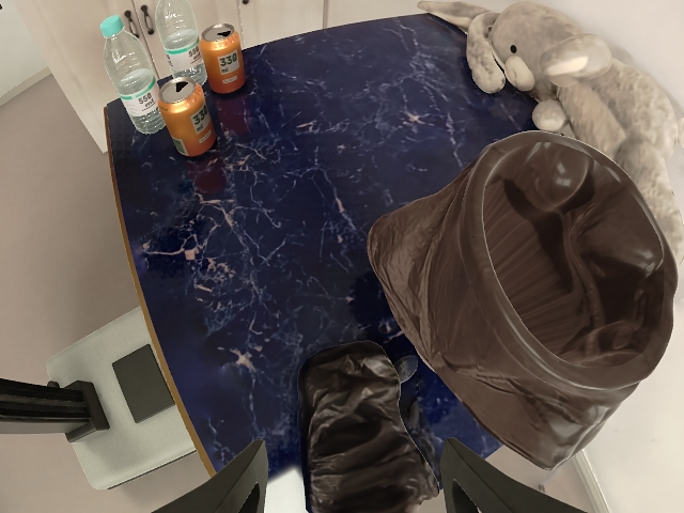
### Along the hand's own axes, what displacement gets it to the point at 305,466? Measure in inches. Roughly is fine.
left 2, then down 9, then forward 8

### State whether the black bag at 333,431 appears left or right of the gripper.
left

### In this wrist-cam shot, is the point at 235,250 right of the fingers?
no

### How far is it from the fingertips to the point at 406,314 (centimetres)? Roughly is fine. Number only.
24

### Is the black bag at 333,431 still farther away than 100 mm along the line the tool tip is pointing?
yes

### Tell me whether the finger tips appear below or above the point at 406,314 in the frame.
below

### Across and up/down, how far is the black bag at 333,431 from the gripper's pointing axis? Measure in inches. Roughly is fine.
left 1, then down 7

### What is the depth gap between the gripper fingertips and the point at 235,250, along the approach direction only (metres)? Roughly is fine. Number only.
0.35

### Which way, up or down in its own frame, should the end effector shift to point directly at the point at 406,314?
down

